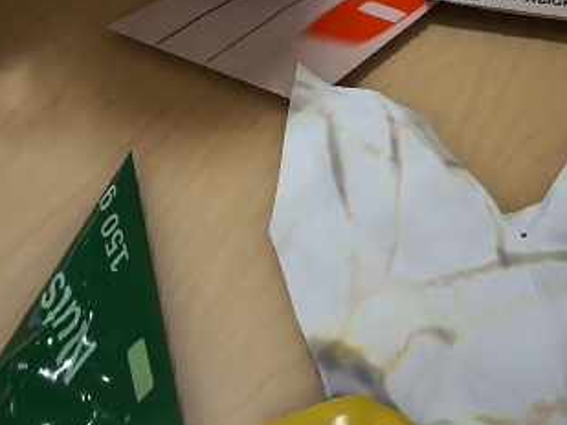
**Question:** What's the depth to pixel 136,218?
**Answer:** 576 millimeters.

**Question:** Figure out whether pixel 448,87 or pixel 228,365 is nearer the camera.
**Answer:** Pixel 228,365.

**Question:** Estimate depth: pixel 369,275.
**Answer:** 551 millimeters.

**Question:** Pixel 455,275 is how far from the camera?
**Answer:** 543 millimeters.

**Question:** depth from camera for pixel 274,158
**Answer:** 610 millimeters.

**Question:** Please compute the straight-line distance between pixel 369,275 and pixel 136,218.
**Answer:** 91 millimeters.

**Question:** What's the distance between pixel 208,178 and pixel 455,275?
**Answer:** 114 millimeters.

